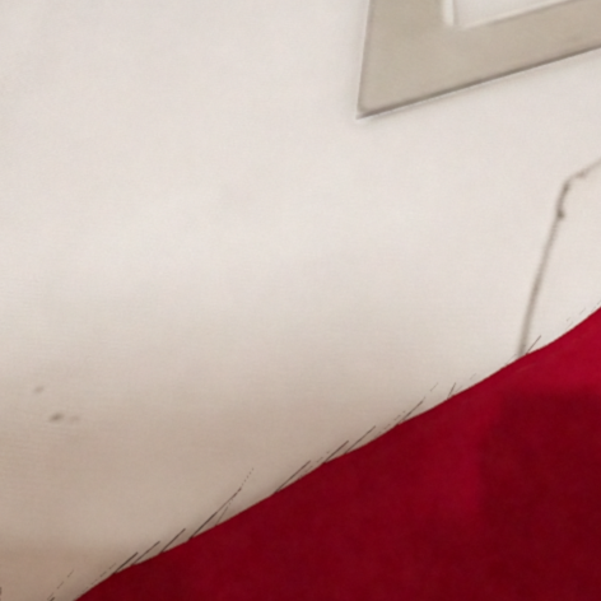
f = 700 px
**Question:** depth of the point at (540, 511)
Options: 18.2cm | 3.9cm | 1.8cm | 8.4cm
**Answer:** 18.2cm

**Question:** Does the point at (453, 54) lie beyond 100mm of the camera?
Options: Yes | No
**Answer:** Yes

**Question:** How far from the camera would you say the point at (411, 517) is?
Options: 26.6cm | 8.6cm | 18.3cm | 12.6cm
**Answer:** 18.3cm

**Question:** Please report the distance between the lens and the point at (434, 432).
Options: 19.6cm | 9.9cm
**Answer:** 19.6cm

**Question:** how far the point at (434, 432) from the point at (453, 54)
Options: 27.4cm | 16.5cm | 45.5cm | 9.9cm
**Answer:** 16.5cm

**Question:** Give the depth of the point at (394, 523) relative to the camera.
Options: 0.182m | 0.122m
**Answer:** 0.182m

